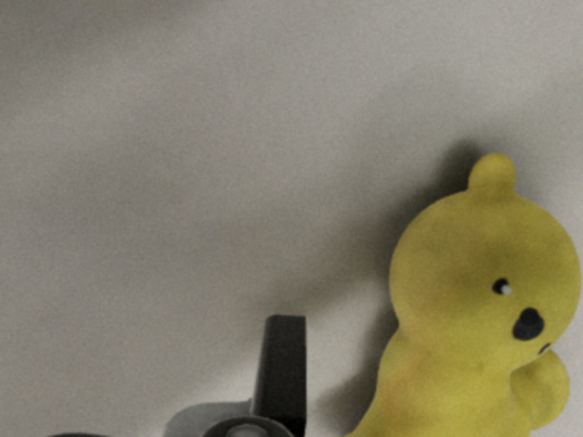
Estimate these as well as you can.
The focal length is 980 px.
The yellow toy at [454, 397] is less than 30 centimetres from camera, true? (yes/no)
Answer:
Yes.
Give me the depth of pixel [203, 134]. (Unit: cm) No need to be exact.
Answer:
21
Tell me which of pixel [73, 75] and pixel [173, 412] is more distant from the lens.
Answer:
pixel [173, 412]
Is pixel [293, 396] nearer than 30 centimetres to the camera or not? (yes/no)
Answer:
Yes.
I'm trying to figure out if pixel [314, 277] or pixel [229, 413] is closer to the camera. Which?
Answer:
pixel [229, 413]
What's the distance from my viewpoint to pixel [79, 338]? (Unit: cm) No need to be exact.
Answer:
22
